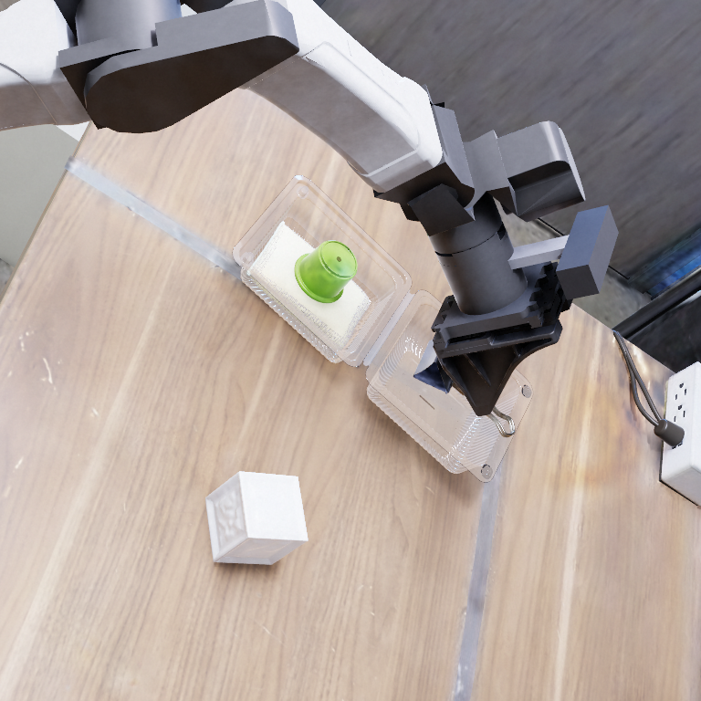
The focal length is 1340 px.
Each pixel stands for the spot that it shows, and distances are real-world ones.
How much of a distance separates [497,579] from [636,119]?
173.5 cm

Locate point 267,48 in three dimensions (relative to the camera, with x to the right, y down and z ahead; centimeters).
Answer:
(-4.6, -16.7, 74.2)

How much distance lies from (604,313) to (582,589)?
1.781 m

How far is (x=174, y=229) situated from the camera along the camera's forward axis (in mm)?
1143

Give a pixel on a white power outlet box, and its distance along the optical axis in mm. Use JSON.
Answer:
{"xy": [681, 412], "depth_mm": 1389}

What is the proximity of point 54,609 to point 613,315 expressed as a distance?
220.3 cm

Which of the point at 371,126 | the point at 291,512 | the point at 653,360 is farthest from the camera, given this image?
the point at 653,360

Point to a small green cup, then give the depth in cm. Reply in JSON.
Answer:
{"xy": [329, 282], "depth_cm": 115.2}

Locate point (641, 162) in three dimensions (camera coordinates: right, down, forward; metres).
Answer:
(0.605, -0.390, 2.789)

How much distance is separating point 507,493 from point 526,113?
1658 mm

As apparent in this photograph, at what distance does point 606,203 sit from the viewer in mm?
2890

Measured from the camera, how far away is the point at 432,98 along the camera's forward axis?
2.766 meters

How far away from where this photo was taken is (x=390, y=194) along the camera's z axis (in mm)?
924

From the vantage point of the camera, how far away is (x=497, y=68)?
8.789ft

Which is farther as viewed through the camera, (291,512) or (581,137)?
(581,137)

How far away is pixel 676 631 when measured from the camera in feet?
4.171

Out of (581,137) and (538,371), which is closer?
(538,371)

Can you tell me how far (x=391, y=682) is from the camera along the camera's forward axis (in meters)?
1.053

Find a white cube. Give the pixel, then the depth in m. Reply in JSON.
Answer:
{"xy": [272, 523], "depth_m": 0.991}

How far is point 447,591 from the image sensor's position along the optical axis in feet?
3.707
